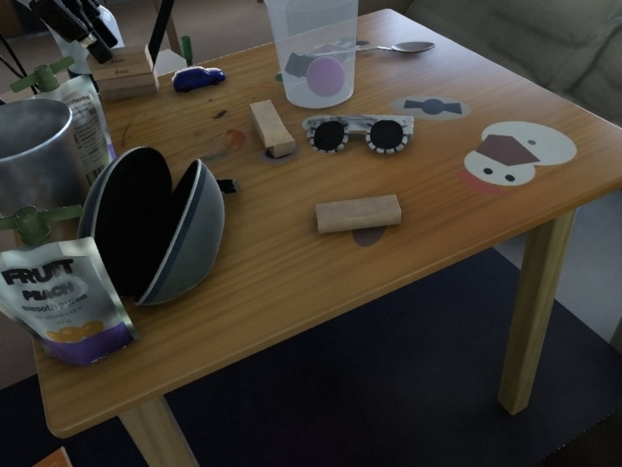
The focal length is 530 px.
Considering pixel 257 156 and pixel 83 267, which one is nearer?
pixel 83 267

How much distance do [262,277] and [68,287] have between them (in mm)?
151

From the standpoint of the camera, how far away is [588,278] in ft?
3.82

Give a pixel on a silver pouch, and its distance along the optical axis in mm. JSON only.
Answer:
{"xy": [48, 286], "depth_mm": 343}

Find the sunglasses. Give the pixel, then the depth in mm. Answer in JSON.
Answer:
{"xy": [377, 126], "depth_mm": 561}

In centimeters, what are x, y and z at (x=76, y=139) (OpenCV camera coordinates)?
(-23.1, -9.3, 51.8)

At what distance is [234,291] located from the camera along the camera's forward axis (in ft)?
1.41

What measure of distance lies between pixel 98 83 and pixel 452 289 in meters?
0.77

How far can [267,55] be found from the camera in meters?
0.77

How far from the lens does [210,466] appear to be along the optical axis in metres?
0.87

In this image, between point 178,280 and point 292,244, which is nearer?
point 178,280

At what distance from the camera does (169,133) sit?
0.63 meters

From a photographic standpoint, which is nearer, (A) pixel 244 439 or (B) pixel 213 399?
(A) pixel 244 439

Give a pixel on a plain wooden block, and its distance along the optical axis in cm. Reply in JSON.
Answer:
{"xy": [110, 96], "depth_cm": 70.4}

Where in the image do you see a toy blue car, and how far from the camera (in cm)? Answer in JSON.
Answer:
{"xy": [188, 78], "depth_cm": 69.8}

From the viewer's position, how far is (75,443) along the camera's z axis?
0.93 meters

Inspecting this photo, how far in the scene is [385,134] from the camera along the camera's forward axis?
1.827 feet

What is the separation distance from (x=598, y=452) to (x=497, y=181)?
0.82 meters

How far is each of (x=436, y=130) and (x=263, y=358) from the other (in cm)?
60.9

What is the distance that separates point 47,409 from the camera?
364 mm

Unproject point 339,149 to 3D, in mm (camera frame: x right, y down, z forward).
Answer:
(31, -90, 565)
